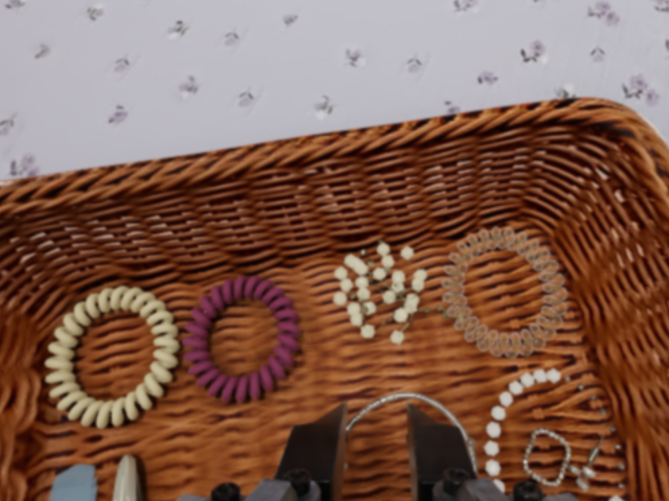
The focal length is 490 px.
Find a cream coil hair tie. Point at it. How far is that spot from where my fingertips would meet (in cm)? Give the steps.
Where the fingertips would meet: at (376, 409), depth ~ 16.2 cm
Cream coil hair tie: at (167, 377), depth ~ 20.1 cm
Forward = object depth - fingertip depth = 20.1 - 16.2 = 3.9 cm
Right of the fingertips ~ -8.6 cm
Down from the fingertips ~ 0.5 cm
Straight-line distance = sqrt(forward**2 + right**2 + down**2) = sqrt(3.9**2 + (-8.6)**2 + 0.5**2) = 9.5 cm
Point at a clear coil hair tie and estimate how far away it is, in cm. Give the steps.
Location: (543, 253)
Opposite edges: (492, 229), (515, 356)
Apparent span = sqrt((515 - 492)**2 + (356 - 229)**2) = 129 px
Real span ~ 5.5 cm
Depth = focal length * real span / apparent span = 490 * 5.5 / 129 = 20.9 cm
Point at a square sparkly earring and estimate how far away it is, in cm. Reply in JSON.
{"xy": [553, 484], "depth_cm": 18.6}
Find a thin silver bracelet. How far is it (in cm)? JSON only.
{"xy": [470, 442], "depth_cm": 19.2}
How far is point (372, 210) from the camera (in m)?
0.214
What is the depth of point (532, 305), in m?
0.218
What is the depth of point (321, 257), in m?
0.228
